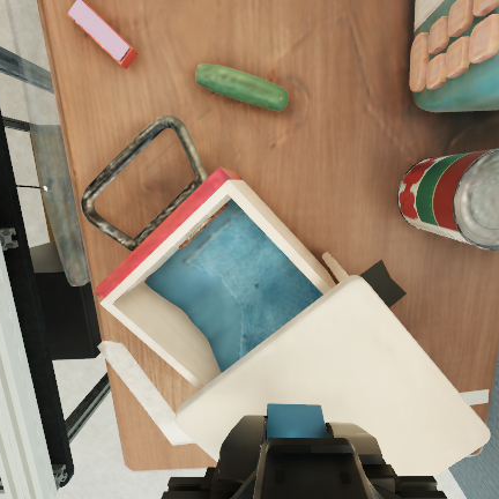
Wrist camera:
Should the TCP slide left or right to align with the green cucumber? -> left
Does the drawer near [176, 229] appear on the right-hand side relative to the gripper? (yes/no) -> no
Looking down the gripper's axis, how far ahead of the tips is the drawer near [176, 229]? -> 0.028 m
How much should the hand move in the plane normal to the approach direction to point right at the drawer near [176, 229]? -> 0.070 m to the left, 0.103 m up
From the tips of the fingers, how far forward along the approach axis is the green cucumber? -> 0.073 m
